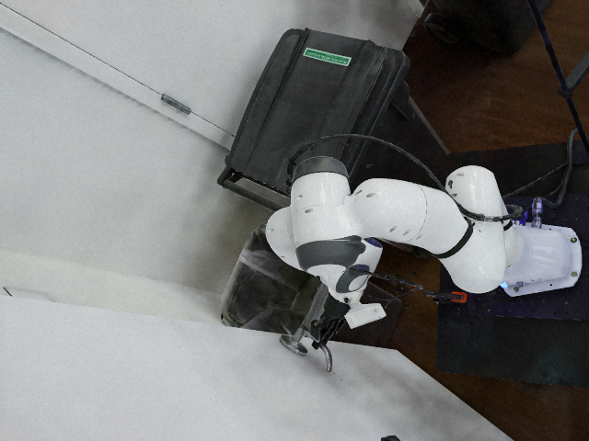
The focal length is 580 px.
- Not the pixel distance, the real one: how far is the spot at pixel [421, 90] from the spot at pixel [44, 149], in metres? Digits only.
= 1.7
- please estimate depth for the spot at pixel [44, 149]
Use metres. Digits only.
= 1.6
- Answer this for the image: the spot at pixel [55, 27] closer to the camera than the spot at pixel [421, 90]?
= Yes.
